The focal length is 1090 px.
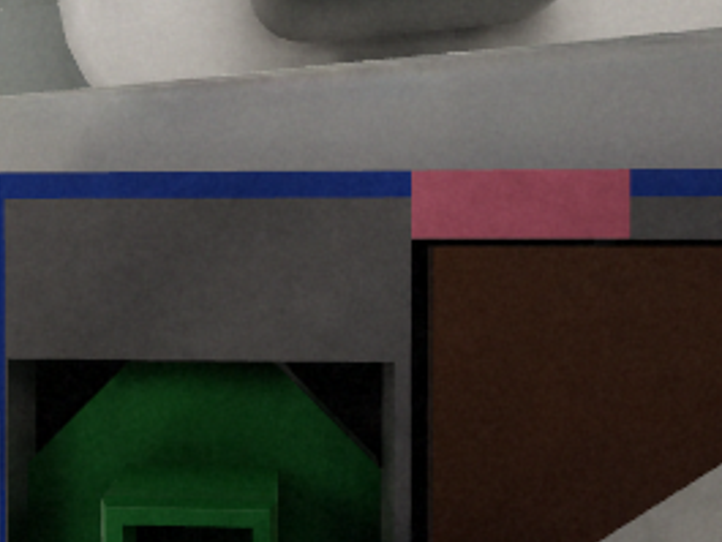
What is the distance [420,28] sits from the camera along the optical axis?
757 millimetres

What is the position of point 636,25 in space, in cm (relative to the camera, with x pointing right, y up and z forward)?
(18.5, 16.9, 78.5)

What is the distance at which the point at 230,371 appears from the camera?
0.699ft

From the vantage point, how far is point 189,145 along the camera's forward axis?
243 mm

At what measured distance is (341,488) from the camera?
21.5 cm

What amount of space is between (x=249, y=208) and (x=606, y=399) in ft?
0.24

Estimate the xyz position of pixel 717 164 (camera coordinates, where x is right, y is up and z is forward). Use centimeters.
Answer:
(7.6, 2.3, 25.2)

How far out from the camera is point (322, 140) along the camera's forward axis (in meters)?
0.25

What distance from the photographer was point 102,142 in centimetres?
24.2

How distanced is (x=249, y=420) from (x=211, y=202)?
44 mm

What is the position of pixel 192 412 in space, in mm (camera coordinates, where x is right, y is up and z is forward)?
(-33, -28, 213)

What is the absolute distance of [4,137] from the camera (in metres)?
0.24

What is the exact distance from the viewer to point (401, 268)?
20.5cm

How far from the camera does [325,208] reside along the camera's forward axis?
20.4 centimetres
